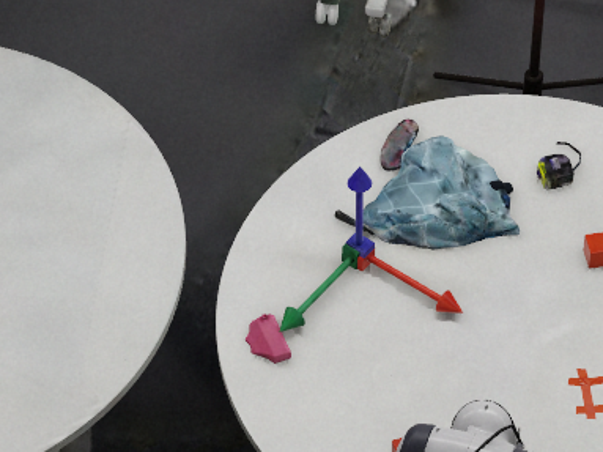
How far away does the red-orange block at (602, 255) sit from the point where this was shot? Report lengths in feet. Reply in plain English. Answer: Around 14.8 feet.
Edge to edge, how wide is the light blue cloth at (444, 207)? Report lengths in feet. Reply in plain English. Answer: Around 0.9 feet across.
Where along the depth axis is the light blue cloth at (444, 207), counting from the camera? Report lengths in feet. Reply in plain English. Answer: The light blue cloth at (444, 207) sits about 15.1 feet away.
